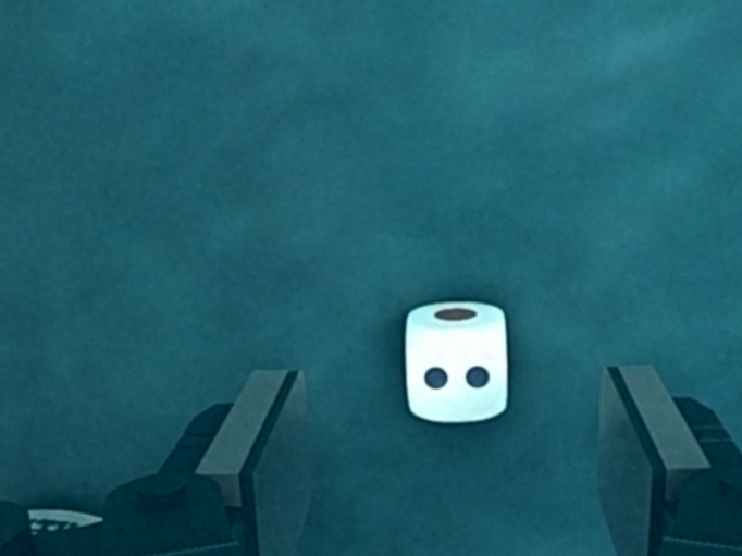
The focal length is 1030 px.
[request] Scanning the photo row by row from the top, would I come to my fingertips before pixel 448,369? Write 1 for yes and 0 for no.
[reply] 0
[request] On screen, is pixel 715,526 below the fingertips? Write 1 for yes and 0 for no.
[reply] 1
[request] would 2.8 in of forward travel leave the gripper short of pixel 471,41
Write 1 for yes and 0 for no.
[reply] 0
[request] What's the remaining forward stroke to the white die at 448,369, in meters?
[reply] 0.029 m
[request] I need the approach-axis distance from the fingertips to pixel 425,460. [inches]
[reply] 1.9 in
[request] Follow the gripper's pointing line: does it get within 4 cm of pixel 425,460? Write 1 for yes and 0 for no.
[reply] 1
